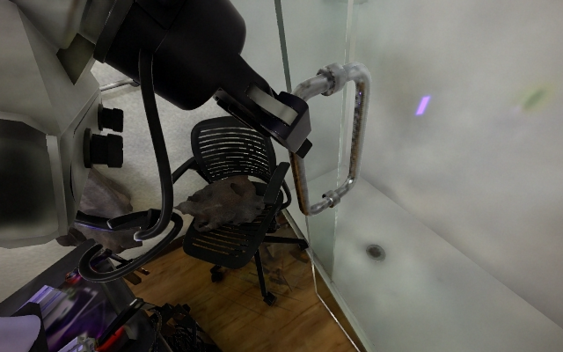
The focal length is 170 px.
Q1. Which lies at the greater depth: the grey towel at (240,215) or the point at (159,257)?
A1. The point at (159,257)

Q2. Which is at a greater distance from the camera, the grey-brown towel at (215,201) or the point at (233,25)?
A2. The grey-brown towel at (215,201)

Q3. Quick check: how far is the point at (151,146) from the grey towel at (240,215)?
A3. 58.4 cm

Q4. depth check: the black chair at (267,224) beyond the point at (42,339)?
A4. Yes

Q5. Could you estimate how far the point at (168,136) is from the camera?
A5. 91.7 cm

